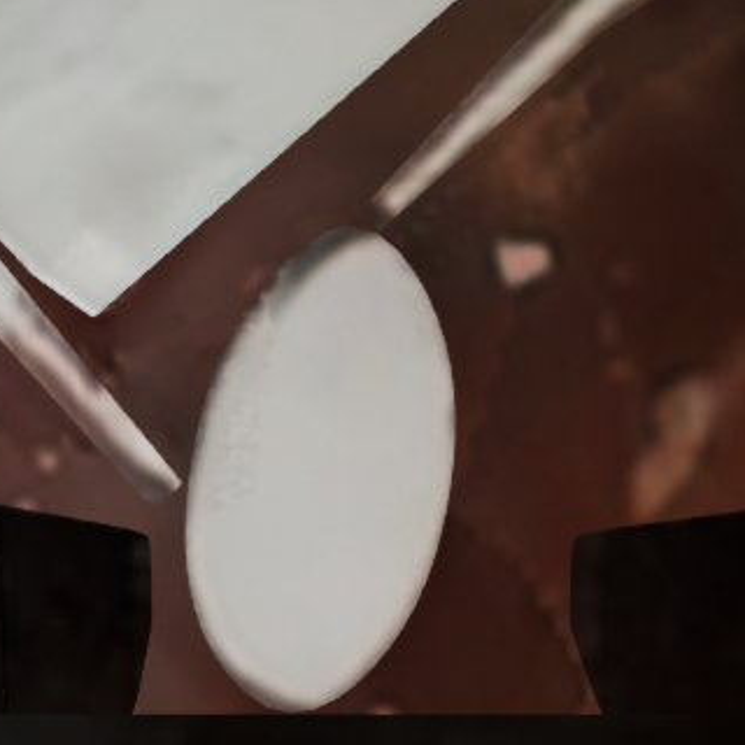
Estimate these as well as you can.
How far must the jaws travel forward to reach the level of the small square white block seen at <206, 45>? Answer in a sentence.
The small square white block seen at <206, 45> is 0.2 in ahead.
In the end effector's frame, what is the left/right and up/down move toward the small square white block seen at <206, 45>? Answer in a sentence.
The sideways and vertical offset from the gripper's axis to the small square white block seen at <206, 45> is 0.7 in left and 2.2 in up.
